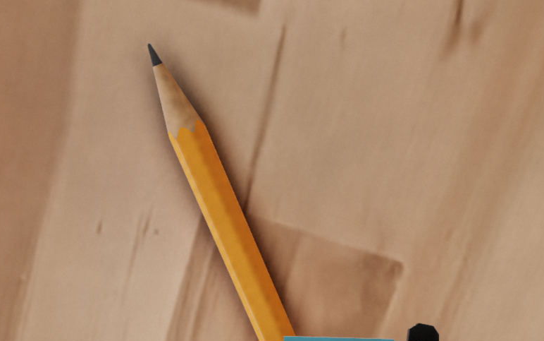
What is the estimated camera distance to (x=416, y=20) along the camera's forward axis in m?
0.15

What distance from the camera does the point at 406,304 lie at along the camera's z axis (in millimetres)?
164

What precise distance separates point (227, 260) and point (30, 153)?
47mm

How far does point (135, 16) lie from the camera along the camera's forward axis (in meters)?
0.15

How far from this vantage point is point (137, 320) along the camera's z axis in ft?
0.55

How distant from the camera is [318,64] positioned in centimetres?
15.2

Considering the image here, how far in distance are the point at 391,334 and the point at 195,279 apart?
0.144ft

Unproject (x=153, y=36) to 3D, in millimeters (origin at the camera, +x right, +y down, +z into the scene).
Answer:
(-23, -26, 152)

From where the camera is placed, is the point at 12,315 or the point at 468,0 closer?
the point at 468,0

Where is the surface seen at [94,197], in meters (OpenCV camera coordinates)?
(-0.037, 0.006, 0.161)

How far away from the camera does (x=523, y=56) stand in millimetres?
150

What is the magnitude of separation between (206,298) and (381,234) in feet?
0.13

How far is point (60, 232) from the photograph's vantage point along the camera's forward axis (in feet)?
0.54

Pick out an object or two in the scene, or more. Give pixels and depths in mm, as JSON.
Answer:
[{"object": "orange pencil", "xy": [192, 143], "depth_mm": 149}]

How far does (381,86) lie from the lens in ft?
0.50
